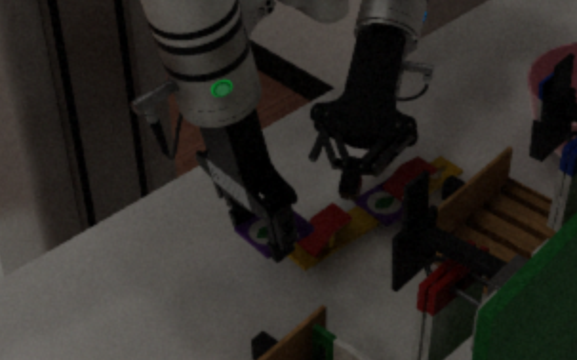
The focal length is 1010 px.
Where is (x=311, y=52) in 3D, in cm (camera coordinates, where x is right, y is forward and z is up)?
(5.0, 220.5, 28.0)

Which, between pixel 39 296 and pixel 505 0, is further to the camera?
pixel 505 0

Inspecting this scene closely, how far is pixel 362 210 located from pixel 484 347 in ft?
1.362

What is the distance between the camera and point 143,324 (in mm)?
790

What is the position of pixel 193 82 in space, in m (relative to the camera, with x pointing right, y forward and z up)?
(-0.059, 0.631, 0.061)

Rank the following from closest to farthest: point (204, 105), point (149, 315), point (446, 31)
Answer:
1. point (204, 105)
2. point (149, 315)
3. point (446, 31)

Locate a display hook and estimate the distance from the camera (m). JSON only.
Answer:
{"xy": [414, 248], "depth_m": 0.577}

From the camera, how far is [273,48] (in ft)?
7.568

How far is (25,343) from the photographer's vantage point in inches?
30.66

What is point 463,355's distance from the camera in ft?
2.489

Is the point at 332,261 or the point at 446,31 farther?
the point at 446,31

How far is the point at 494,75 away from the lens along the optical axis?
1.040m

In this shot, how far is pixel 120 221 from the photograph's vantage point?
34.64 inches

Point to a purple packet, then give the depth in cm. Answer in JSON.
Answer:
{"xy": [385, 206], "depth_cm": 87.4}

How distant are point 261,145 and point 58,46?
42.0 centimetres

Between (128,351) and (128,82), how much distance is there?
1.441 ft

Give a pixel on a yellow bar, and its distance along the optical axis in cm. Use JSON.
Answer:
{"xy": [307, 254], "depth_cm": 83.8}

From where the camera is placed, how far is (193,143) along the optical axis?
2.165 meters

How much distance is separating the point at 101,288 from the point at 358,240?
21.3 cm

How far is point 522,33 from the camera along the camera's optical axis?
3.613 feet
